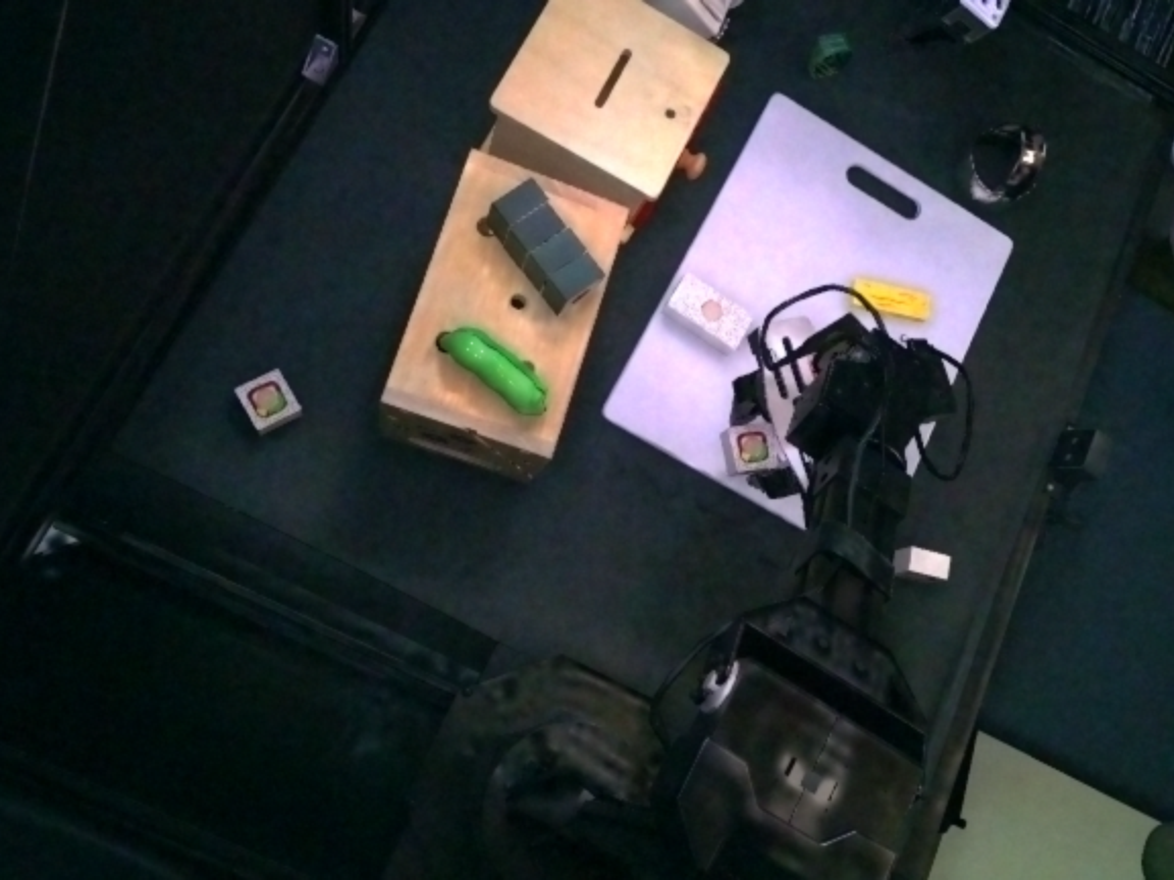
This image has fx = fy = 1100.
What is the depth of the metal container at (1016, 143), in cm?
98.3
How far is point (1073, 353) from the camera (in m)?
1.06
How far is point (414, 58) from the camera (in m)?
0.96
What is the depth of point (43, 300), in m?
0.66
